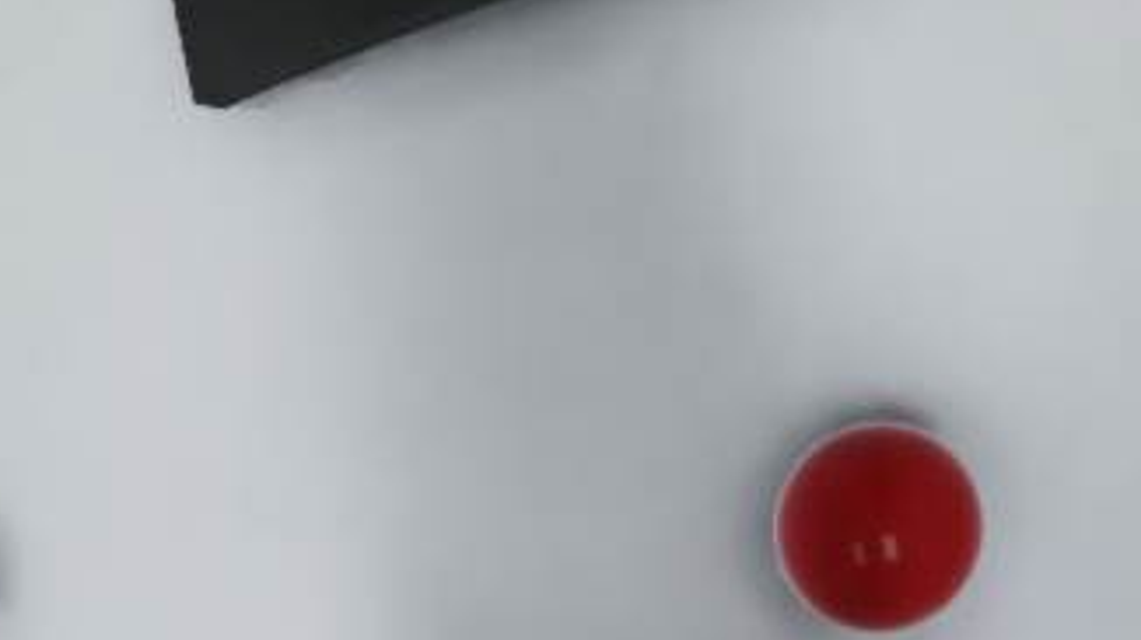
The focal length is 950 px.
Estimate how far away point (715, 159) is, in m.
0.16
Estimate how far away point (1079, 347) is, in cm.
15.3
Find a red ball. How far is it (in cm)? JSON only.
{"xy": [880, 557], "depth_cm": 12.8}
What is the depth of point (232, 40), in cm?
15.3
